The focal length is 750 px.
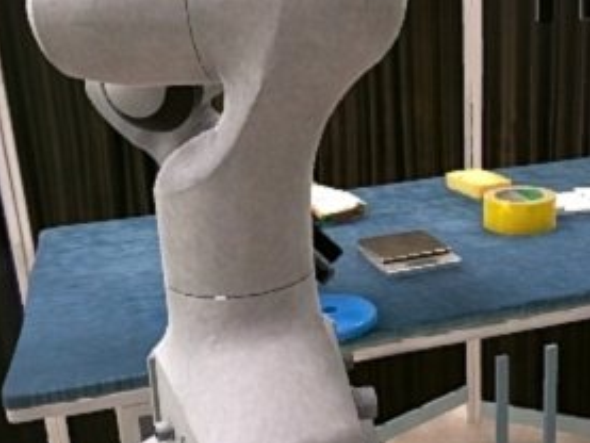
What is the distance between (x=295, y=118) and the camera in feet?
1.56

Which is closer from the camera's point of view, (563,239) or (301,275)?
(301,275)

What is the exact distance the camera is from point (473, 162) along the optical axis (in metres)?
1.75

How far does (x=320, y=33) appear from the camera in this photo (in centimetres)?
44.7

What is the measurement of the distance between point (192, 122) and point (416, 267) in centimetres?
34.9

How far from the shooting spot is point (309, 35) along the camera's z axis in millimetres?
447

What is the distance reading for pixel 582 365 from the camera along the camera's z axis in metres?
1.78

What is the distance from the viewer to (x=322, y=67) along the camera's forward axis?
0.46 metres

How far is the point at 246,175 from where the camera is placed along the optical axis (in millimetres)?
481

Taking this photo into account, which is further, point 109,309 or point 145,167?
point 145,167

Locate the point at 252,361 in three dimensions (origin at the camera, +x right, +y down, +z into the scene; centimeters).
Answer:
(-2.8, 9.2, 49.8)

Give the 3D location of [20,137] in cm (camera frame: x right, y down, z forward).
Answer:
(-49.8, -15.3, 137.7)

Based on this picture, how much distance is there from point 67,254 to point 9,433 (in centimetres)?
54.0

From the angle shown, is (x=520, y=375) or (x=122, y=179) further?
(x=520, y=375)

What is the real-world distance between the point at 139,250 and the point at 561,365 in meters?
1.14

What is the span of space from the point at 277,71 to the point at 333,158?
1142mm

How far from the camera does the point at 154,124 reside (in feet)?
2.31
